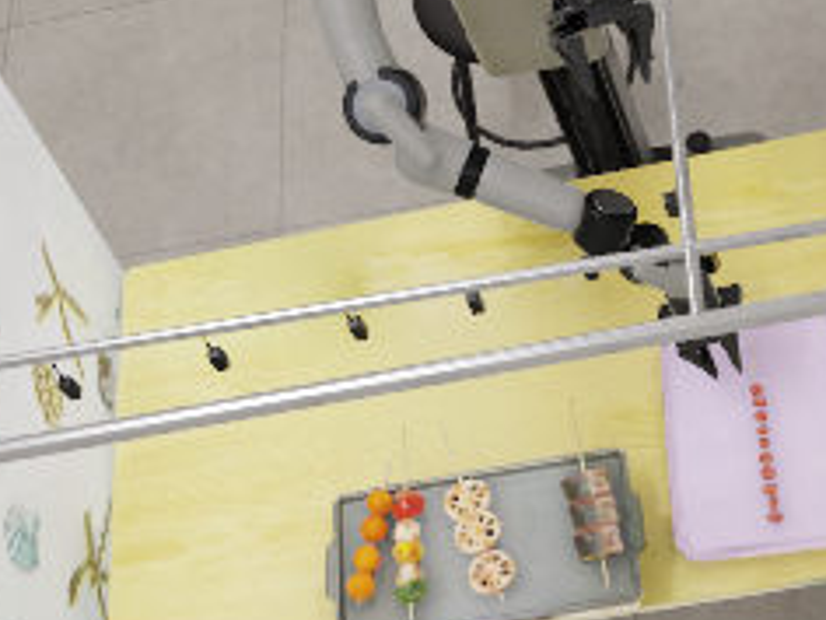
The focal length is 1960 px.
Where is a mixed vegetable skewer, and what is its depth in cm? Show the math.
Position in the image: (414, 579)
Edge pixels: (409, 490), (409, 605)
Size in pixels = 605 - 490 = 115 px
True size: about 13.9 cm
Depth = focal length * true size / size in pixels = 1960 * 13.9 / 115 = 236.9 cm
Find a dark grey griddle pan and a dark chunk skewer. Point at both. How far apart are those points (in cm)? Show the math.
Dark grey griddle pan: at (519, 502), depth: about 232.2 cm
Dark chunk skewer: at (596, 520), depth: about 227.0 cm
Offset across the image: about 9.1 cm
Depth offset = 232.2 - 227.0 = 5.2 cm
Total distance = sqrt(offset across the image^2 + depth offset^2) = sqrt(9.1^2 + 5.2^2) = 10.5 cm
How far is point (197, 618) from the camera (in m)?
2.418
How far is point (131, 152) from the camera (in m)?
3.780
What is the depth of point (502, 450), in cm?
243.6
